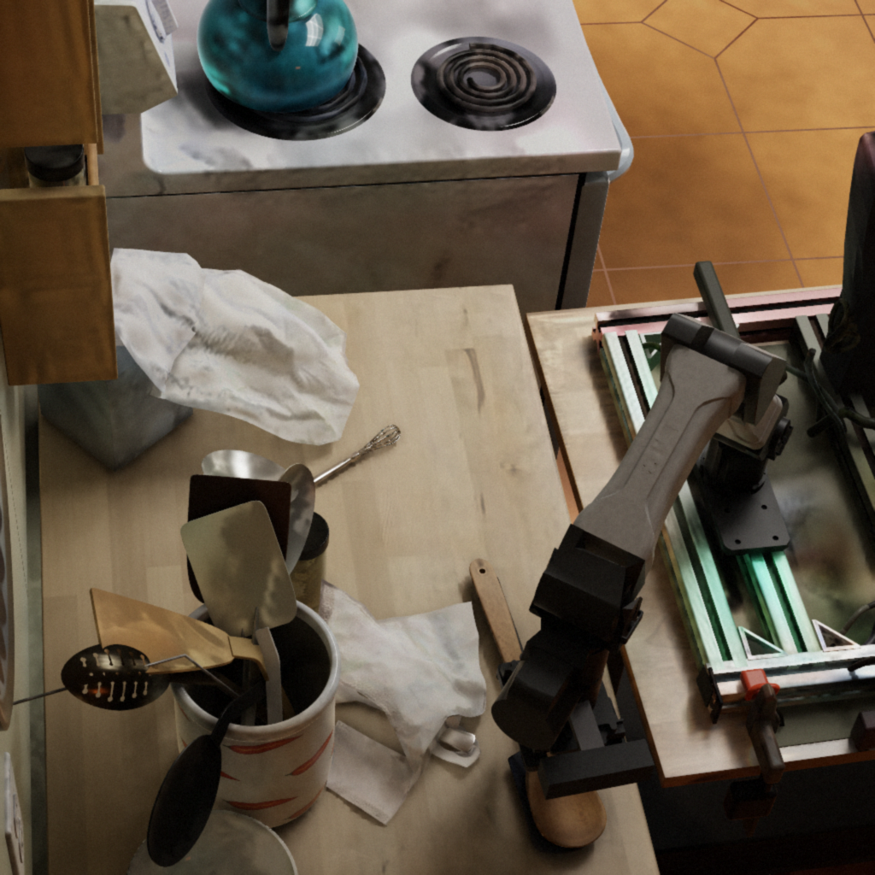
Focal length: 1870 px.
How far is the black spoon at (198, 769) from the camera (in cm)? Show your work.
Physical size ≈ 14.5 cm
Edges: (155, 863), (231, 701)
Size in the image = √((231 - 155)² + (863 - 701)²) = 179 px
Distance = focal length × physical size / size in the image = 1870 × 14.5 / 179 = 151.5 cm
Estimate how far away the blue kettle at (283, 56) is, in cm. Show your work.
Physical size ≈ 18.8 cm
Edges: (199, 56), (356, 56)
Size in the image = 356 - 199 = 157 px
Distance = focal length × physical size / size in the image = 1870 × 18.8 / 157 = 223.9 cm
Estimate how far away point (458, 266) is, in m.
2.379
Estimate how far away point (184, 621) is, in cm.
155.5
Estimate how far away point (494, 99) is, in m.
2.298
